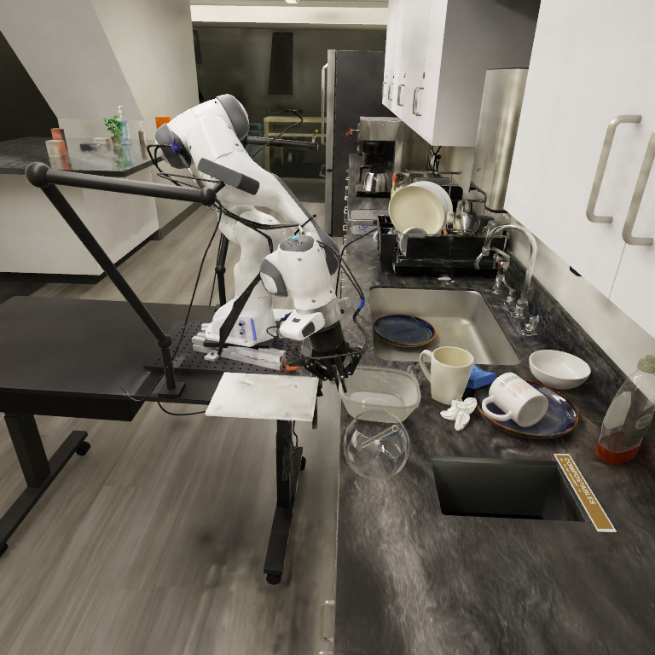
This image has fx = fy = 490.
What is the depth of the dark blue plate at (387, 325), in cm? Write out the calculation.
Physical span ≈ 21.5 cm
Edge pixels: (374, 330), (435, 330)
Span in pixels = 435 - 374 = 61 px
Depth = focal length · physical span / span in pixels = 490 · 21.5 / 61 = 172.7 cm
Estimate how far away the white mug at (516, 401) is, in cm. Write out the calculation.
Physical span ≈ 9.9 cm
Edge pixels: (502, 421), (529, 384)
Span in pixels = √((529 - 502)² + (421 - 384)²) = 46 px
Depth = focal length · physical span / span in pixels = 490 · 9.9 / 46 = 105.5 cm
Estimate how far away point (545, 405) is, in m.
1.04
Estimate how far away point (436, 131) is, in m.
1.74
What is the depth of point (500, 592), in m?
0.72
